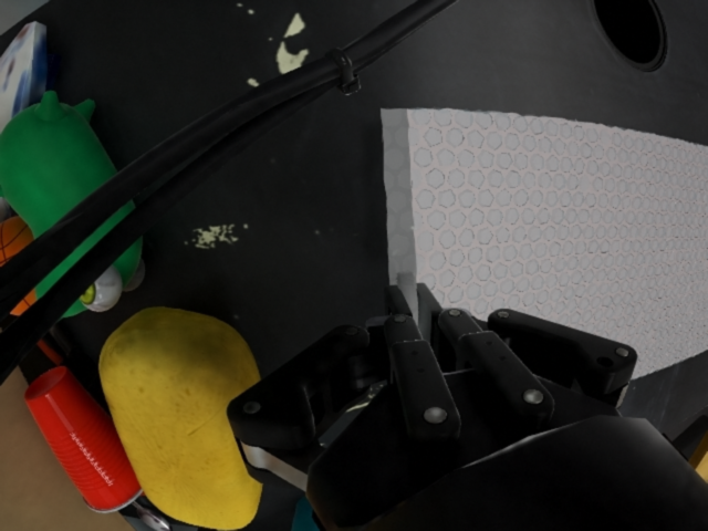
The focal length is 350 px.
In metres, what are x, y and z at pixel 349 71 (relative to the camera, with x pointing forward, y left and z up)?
(0.064, 0.001, 0.040)

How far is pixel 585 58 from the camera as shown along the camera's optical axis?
0.526 feet

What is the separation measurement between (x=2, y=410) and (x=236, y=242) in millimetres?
231

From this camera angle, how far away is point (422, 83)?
166 millimetres

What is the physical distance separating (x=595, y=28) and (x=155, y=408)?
0.326 m

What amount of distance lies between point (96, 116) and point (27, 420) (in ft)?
0.751

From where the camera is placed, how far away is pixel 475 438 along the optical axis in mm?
71

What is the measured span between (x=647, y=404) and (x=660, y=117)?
11.18 inches

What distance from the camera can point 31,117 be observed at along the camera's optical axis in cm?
10.7

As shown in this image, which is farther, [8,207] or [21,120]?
[8,207]

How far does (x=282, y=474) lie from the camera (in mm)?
79

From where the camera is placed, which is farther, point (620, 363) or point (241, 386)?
point (241, 386)

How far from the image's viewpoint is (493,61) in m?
0.163

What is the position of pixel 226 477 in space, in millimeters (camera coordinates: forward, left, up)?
(142, 62, -103)

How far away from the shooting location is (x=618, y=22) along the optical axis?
176 mm

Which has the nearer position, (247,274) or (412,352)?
(412,352)

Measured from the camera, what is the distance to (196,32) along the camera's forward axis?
0.150 metres
